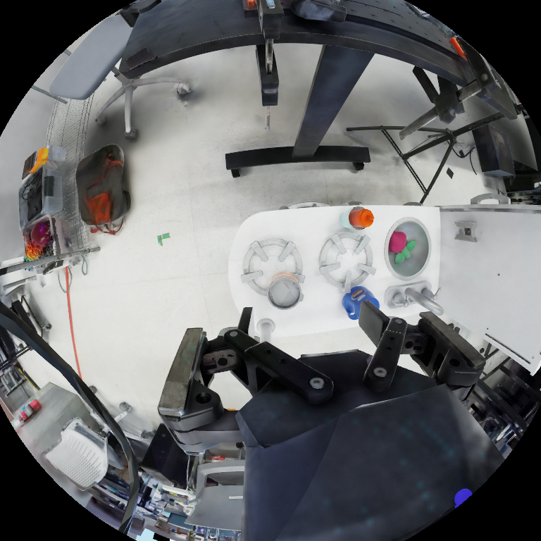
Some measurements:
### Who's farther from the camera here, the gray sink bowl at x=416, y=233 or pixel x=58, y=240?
Pixel x=58, y=240.

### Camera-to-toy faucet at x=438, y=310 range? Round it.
31cm.

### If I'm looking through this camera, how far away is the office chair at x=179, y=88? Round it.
66cm.

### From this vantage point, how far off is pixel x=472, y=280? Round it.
33cm.

